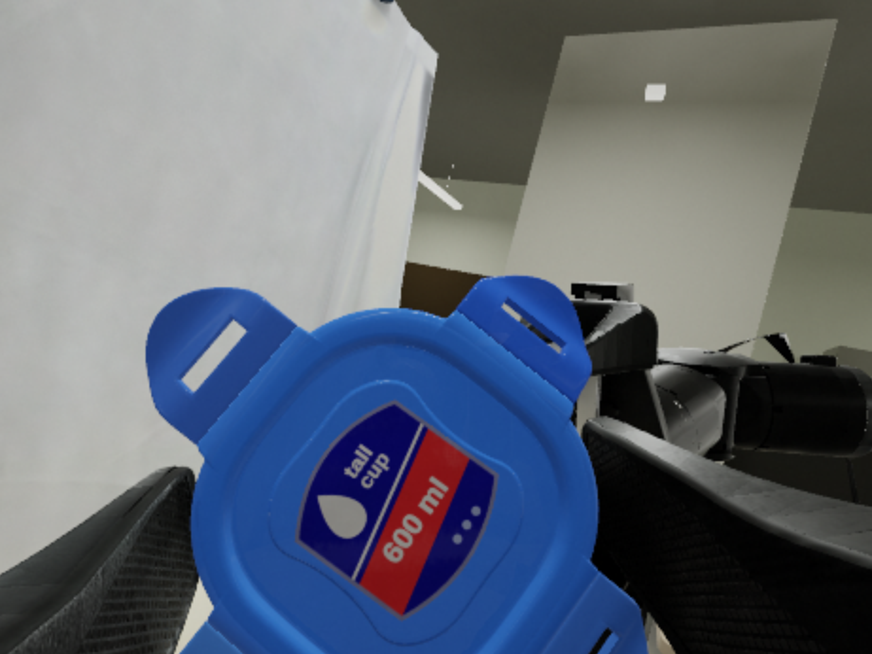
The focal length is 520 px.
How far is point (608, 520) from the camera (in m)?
0.110
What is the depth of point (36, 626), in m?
0.061
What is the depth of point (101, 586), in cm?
7.5
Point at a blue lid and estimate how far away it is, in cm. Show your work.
Pixel: (331, 492)
Opposite edges: (195, 485), (593, 469)
Apparent span = √((593 - 195)² + (485 - 469)²) = 398 px
Physical span ≈ 8.4 cm
Distance = focal length · physical span / apparent span = 520 · 8.4 / 398 = 11.0 cm
